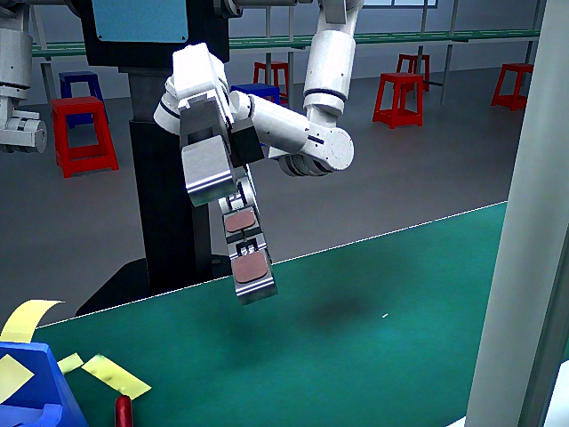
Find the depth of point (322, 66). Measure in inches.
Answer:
38.3 inches
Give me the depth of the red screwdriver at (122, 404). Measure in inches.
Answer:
14.5 inches
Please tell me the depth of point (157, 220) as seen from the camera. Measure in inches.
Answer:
47.9 inches
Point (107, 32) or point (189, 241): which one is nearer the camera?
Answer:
point (107, 32)
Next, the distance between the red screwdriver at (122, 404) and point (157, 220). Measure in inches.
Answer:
34.7 inches
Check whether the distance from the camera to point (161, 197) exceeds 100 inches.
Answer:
no
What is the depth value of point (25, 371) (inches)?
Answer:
11.5 inches
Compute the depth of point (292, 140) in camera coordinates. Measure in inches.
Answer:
33.3 inches
